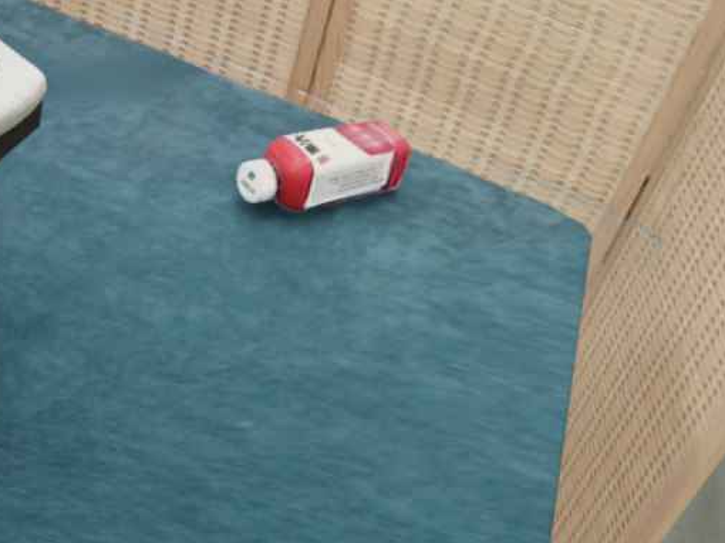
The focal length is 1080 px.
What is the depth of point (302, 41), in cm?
156.5
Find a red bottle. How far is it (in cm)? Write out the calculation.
Pixel: (368, 149)
Endpoints: (331, 128), (346, 200)
Apparent span = √((346 - 331)² + (200 - 128)²) = 74 px
Physical span ≈ 7.4 cm
Distance = focal length · physical span / apparent span = 1080 · 7.4 / 74 = 108.0 cm
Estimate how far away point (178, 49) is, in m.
1.629
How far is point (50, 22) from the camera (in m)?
1.226
